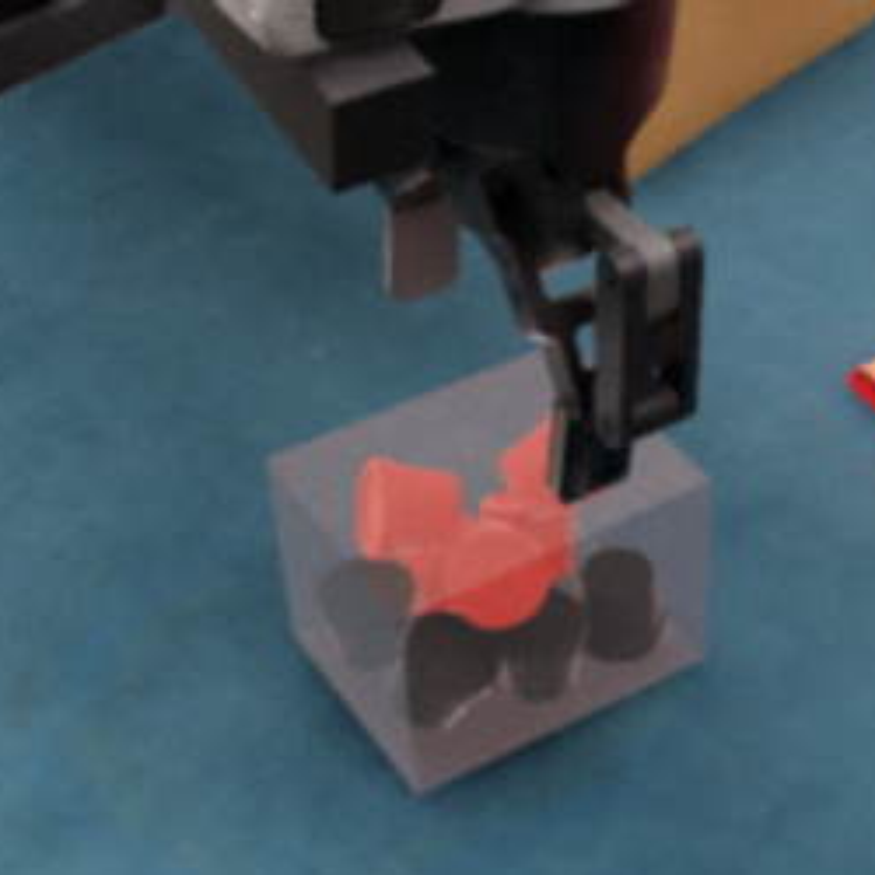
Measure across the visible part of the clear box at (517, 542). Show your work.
True size ≈ 14.3 cm
Edge pixels: (301, 647), (688, 461)
Size in pixels = sqrt((688 - 301)^2 + (647 - 461)^2) = 429 px
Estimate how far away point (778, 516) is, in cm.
77.1
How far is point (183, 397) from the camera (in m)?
0.813
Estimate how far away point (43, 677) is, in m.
0.702
